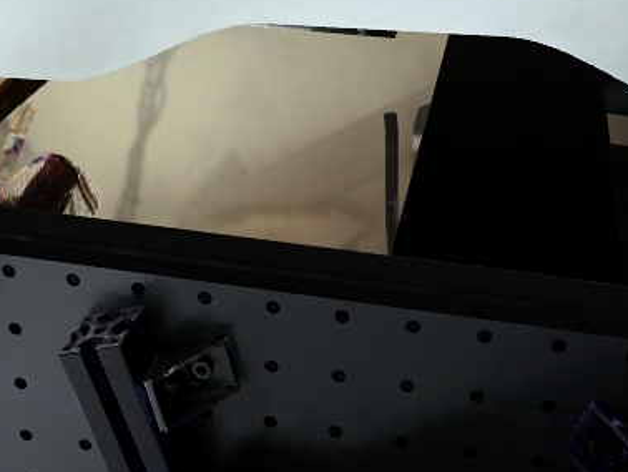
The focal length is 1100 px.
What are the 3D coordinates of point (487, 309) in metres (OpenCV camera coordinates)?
(0.072, 0.031, 0.458)

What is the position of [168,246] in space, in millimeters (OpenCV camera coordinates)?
(-64, 5, 489)

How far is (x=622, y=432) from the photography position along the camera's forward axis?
17.50 inches

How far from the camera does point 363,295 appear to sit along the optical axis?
0.47 m

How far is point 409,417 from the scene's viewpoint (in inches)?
19.01

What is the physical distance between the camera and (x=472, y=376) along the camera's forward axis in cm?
46.6

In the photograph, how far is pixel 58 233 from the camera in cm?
49.7

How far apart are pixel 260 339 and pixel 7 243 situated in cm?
12.2

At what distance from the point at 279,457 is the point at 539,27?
0.23 metres

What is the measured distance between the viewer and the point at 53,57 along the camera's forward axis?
0.47 meters

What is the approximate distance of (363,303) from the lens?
460 millimetres

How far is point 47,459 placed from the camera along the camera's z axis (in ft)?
1.77

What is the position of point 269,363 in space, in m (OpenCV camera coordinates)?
(-0.019, 0.056, 0.487)

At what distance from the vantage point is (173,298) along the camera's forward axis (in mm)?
479

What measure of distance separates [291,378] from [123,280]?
0.09m
